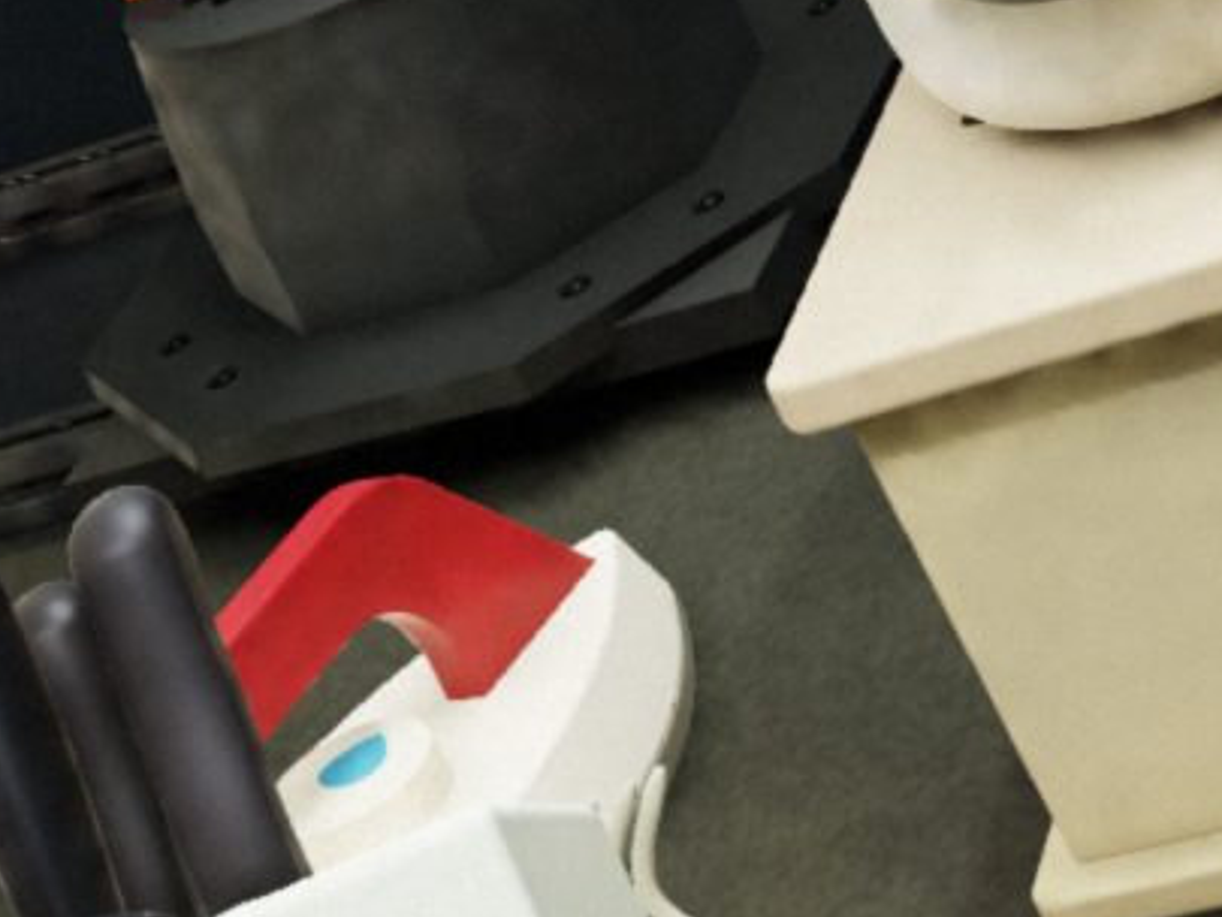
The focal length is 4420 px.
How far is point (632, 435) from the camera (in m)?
0.953
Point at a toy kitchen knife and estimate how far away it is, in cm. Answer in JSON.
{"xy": [209, 782], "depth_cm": 55.3}
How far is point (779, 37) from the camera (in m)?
1.029
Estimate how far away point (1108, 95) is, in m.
0.667
